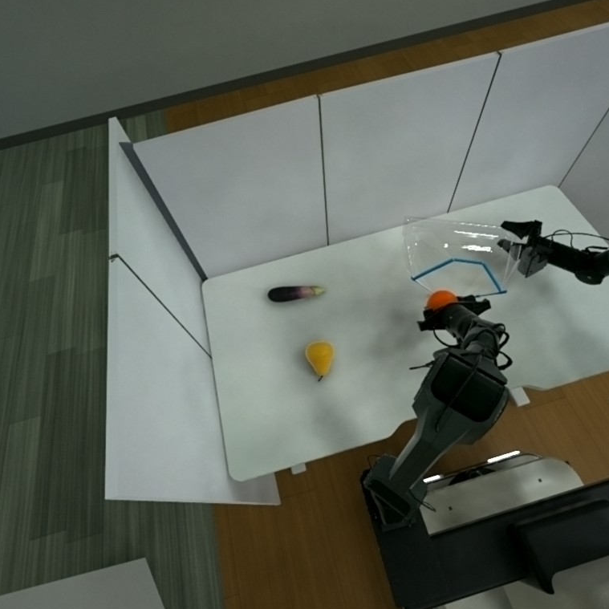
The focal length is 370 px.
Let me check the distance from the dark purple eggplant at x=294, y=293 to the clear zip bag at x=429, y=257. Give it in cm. Around 38 centimeters
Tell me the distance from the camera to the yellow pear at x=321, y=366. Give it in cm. Around 93 centimeters
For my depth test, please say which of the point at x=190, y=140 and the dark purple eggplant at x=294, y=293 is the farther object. The dark purple eggplant at x=294, y=293
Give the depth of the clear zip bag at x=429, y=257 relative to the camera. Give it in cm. Around 93 centimeters
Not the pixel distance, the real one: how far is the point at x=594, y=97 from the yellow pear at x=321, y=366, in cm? Around 100 centimeters
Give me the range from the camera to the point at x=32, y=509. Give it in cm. Around 157 centimeters
